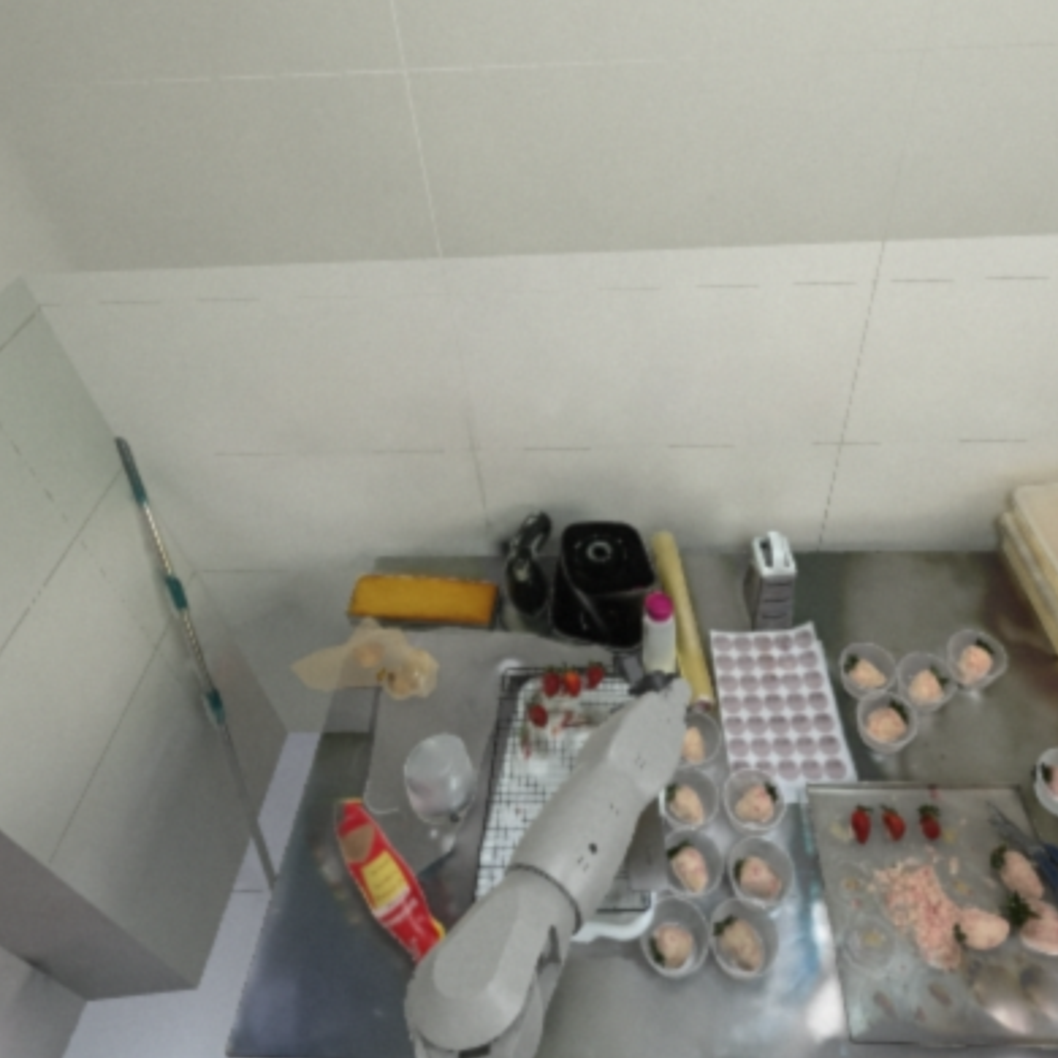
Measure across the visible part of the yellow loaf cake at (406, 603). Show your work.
Physical span ≈ 30.5 cm
Opposite edges: (350, 600), (498, 608)
Span in pixels = √((498 − 350)² + (608 − 600)²) = 148 px
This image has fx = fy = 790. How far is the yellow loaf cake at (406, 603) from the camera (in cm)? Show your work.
Depth = focal length × physical span / span in pixels = 790 × 30.5 / 148 = 162.8 cm
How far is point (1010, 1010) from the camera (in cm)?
106.6
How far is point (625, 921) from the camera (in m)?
1.167
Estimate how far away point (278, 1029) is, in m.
1.097
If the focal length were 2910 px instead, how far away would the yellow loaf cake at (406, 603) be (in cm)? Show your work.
Depth = focal length × physical span / span in pixels = 2910 × 30.5 / 148 = 599.7 cm
